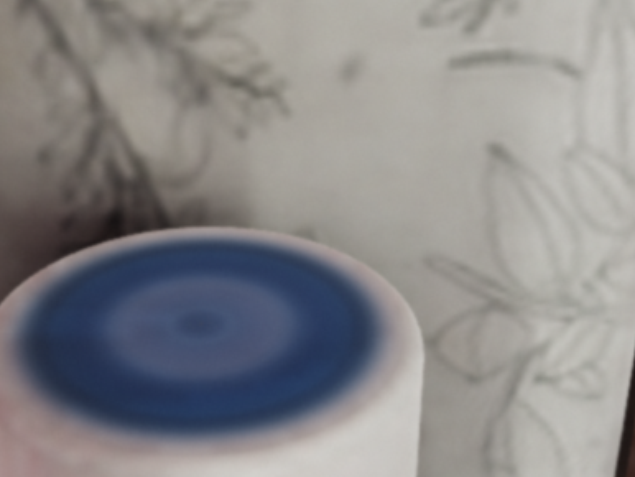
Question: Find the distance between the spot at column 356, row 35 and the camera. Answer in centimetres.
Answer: About 9.9 centimetres

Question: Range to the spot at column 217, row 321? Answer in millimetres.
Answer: About 74 millimetres

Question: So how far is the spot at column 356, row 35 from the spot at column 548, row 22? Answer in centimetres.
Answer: About 1.7 centimetres

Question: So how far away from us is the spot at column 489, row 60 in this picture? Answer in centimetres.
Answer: About 10.1 centimetres

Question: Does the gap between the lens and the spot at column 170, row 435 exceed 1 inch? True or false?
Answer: True

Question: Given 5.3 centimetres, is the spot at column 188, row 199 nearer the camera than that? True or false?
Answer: False

